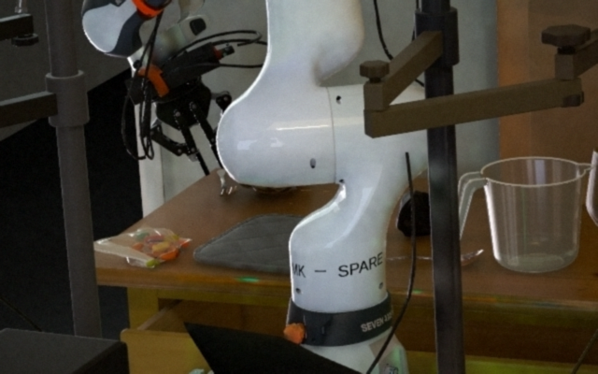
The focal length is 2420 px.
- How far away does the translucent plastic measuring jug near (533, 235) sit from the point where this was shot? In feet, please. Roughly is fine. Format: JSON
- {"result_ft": 10}
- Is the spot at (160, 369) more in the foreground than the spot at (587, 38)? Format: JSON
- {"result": false}
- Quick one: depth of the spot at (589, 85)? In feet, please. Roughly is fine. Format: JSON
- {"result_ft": 11}
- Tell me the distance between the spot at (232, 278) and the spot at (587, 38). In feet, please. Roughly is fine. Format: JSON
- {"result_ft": 3}
